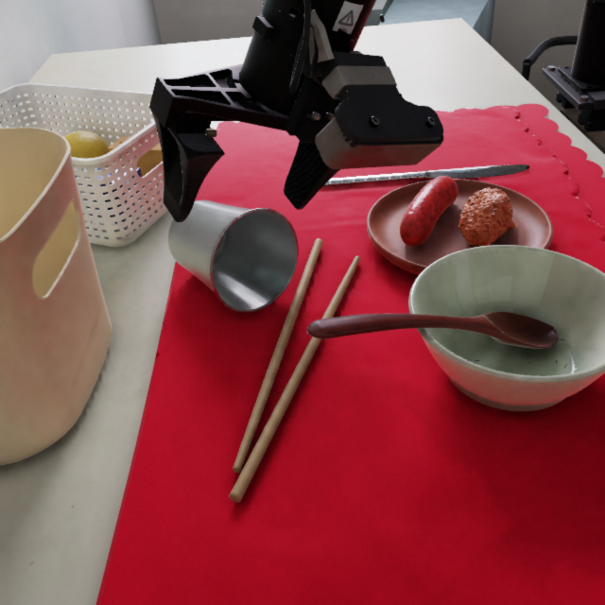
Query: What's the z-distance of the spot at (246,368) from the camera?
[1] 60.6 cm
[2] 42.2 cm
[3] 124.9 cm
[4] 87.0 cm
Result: 2
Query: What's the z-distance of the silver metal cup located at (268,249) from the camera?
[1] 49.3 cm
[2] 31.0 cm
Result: 1
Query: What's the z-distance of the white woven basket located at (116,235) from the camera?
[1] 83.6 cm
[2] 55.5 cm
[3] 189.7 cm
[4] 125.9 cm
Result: 2
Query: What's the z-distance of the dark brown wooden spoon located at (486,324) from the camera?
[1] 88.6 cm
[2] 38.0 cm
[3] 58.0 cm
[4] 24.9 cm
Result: 2
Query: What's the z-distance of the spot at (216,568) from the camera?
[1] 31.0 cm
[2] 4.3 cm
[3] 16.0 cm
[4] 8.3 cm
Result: 1
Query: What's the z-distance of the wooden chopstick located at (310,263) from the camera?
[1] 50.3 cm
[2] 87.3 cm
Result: 1
